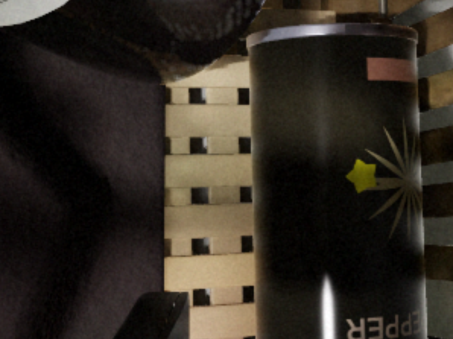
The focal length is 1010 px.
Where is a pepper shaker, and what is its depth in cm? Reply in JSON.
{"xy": [344, 221], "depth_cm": 22.2}
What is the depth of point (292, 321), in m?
0.224
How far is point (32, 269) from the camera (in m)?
0.215
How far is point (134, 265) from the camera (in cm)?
24.1
